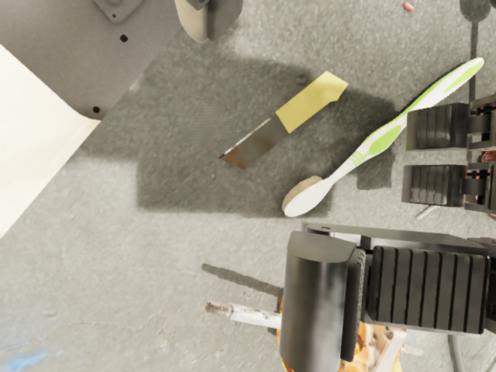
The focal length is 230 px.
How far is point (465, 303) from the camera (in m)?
0.060
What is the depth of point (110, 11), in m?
0.410
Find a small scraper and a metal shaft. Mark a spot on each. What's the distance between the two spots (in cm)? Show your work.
Small scraper: at (294, 115), depth: about 16.0 cm
Metal shaft: at (235, 315), depth: about 12.4 cm
Difference across the image: about 12.7 cm
Depth difference = 16.0 - 12.4 = 3.6 cm
Straight-line distance = sqrt(difference across the image^2 + depth difference^2) = sqrt(12.7^2 + 3.6^2) = 13.2 cm
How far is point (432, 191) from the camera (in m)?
0.124
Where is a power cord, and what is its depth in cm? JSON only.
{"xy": [458, 368], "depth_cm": 22.5}
